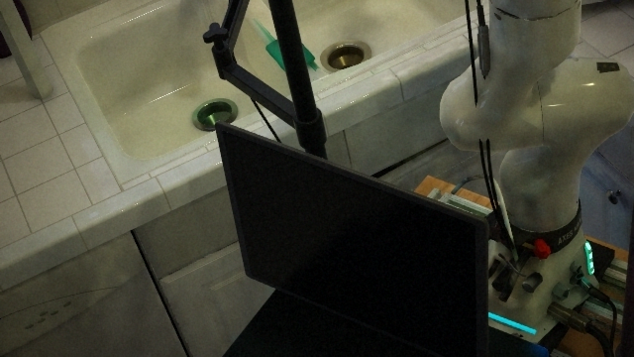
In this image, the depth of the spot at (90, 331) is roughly 1.92 metres.
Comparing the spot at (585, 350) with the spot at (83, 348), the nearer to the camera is the spot at (585, 350).
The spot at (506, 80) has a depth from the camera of 1.30 metres.
